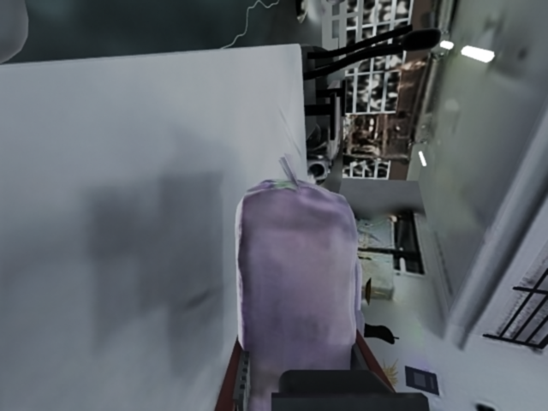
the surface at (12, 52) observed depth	31.5 cm
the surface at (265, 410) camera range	11.8 cm
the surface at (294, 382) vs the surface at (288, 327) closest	the surface at (294, 382)
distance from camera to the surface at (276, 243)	10.6 cm
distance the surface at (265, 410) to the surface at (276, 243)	8.2 cm
